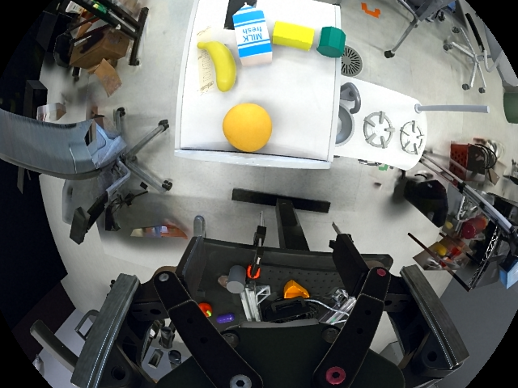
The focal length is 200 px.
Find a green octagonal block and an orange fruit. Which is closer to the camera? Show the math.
Green octagonal block: pixel (328, 40), depth ≈ 20.1 cm
Orange fruit: pixel (251, 135), depth ≈ 22.9 cm
Compare the depths: 20.1 < 22.9
Answer: green octagonal block
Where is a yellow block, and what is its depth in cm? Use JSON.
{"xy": [286, 31], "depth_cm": 20.8}
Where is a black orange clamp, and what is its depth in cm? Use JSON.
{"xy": [260, 230], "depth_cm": 51.1}
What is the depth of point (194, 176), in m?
1.16
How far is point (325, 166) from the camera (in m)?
0.28
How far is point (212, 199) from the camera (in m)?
1.20
